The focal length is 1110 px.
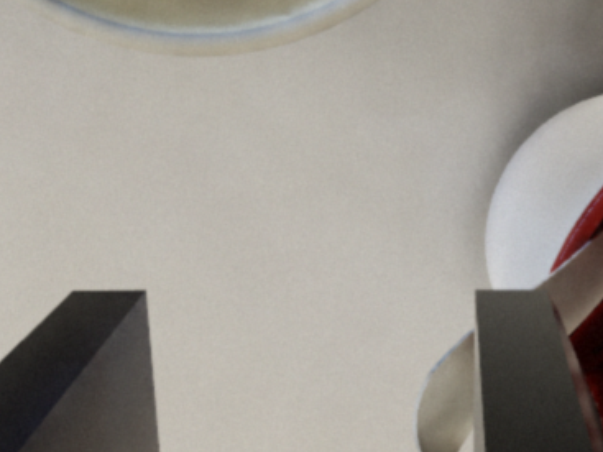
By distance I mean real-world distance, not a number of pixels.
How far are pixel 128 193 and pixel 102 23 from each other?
124 mm

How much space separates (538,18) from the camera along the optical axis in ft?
0.895

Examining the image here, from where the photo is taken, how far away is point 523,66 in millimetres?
275

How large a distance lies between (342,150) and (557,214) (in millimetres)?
102

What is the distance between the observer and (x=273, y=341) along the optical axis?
29.0 centimetres

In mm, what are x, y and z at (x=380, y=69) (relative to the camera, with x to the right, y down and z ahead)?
(20, -38, 276)

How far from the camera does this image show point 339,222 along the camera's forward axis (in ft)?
0.930

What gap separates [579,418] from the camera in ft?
0.209

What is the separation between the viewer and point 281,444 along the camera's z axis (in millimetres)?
295

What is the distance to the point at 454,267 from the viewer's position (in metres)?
0.285

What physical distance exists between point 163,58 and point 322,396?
0.311 ft

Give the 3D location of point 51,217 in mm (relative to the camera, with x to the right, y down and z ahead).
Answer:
(-61, -2, 286)

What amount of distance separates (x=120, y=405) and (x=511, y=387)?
32 millimetres

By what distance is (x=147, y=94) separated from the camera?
11.00 inches

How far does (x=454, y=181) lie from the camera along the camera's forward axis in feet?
0.921

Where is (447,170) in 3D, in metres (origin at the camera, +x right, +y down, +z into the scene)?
(0.037, -0.014, 0.280)
